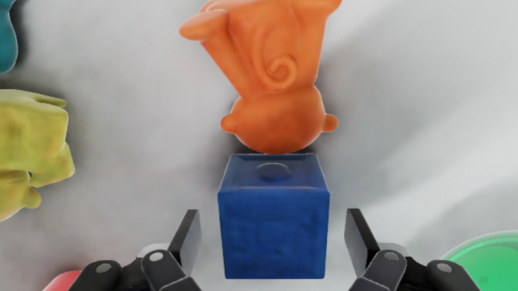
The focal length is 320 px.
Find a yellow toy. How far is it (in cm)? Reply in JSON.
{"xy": [32, 123], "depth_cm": 16.2}
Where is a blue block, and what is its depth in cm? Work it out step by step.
Pixel: (263, 227)
Endpoints: (219, 216), (328, 216)
Span in the image = 328 − 219 = 109 px
True span ≈ 5.3 cm
Depth = focal length × true span ÷ span in the image = 320 × 5.3 ÷ 109 = 15.6 cm
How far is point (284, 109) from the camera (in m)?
0.152
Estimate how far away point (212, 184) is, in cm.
20.9
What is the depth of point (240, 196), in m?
0.151
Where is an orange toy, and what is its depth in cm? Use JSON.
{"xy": [243, 40], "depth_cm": 13.7}
